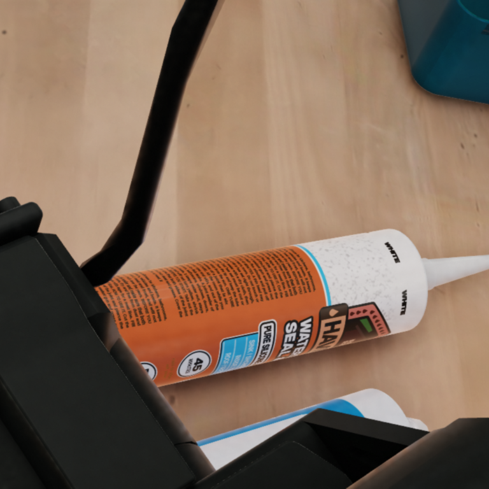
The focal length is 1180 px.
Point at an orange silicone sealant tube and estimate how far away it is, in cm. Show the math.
Pixel: (300, 286)
Endpoints: (303, 243), (321, 350)
Span in the image = sqrt((321 - 303)^2 + (350 - 243)^2) = 109 px
Actual span: about 4.7 cm
Depth = focal length * actual span / span in the image = 1180 * 4.7 / 109 = 50.9 cm
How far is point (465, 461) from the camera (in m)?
0.158
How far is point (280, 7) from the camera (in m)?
0.658
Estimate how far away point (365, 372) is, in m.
0.544
